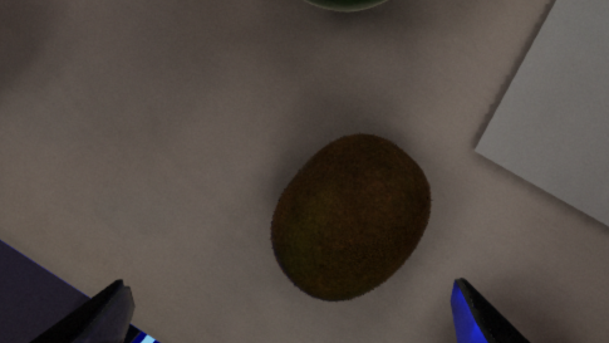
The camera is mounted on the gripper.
Work out how far the brown kiwi located at (319,221) is from the camera's viewpoint. Report lengths in cm. Leave out the unit.
14.7

How wide must the gripper open to fit around the brown kiwi located at (319,221), in cm? Leave out the unit.
6.7

